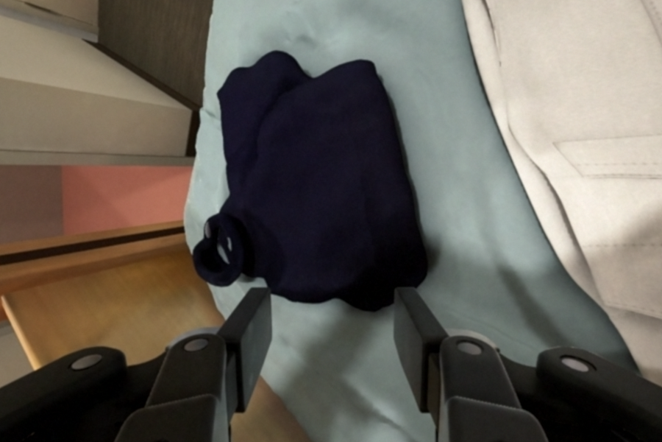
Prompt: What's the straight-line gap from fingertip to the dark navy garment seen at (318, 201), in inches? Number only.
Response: 5.3

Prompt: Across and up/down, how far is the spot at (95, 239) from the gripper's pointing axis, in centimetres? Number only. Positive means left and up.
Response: [+32.6, -3.2]

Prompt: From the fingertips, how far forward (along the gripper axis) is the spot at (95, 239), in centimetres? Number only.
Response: 28.4

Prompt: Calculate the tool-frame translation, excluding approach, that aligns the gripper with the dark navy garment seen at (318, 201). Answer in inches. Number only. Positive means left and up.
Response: [+0.5, +1.3]

